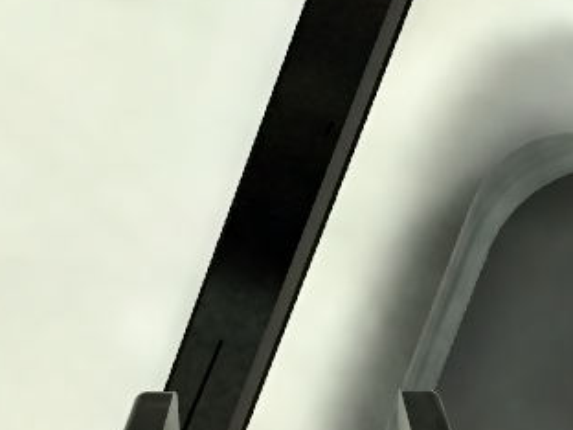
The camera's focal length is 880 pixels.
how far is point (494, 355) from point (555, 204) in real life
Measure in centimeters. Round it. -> Around 4 cm.
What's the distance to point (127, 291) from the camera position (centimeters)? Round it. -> Around 23 cm.
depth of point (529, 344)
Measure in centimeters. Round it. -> Around 22 cm.
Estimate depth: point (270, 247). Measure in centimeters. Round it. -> Around 96 cm.
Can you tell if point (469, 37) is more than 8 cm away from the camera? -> Yep.
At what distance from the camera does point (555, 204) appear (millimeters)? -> Around 204 mm.
